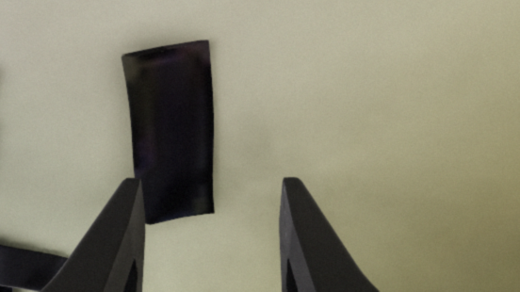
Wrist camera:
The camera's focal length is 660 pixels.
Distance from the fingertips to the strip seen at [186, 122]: 1.6cm.
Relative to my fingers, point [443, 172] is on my right.
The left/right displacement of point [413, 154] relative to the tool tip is 4.1cm to the right.
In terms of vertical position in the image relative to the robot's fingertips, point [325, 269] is further down.
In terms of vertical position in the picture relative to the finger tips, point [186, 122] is further up.
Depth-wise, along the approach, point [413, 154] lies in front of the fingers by 1.1cm.
